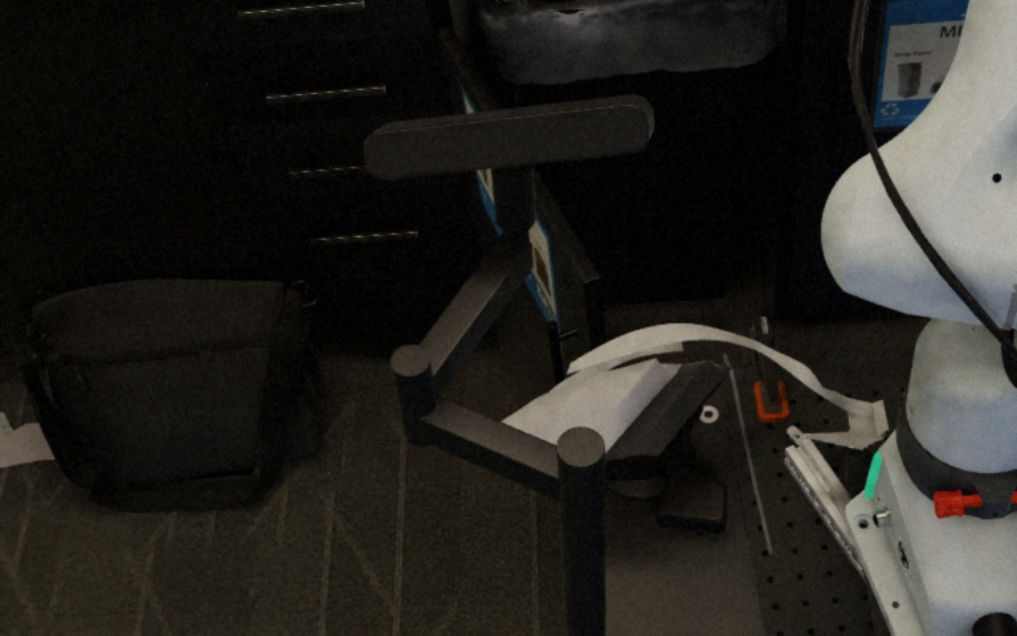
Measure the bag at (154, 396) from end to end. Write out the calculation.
Real span: about 43.6 cm
Edge pixels: (33, 405), (325, 384)
Apparent span = sqrt((325 - 33)^2 + (405 - 384)^2) = 293 px
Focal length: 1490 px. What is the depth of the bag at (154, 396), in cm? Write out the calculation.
Depth = focal length * real span / apparent span = 1490 * 43.6 / 293 = 221.7 cm
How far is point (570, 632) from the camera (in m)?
1.018
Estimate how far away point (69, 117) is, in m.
1.978
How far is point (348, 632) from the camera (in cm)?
211.5
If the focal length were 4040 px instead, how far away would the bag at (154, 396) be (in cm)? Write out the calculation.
Depth = focal length * real span / apparent span = 4040 * 43.6 / 293 = 601.2 cm
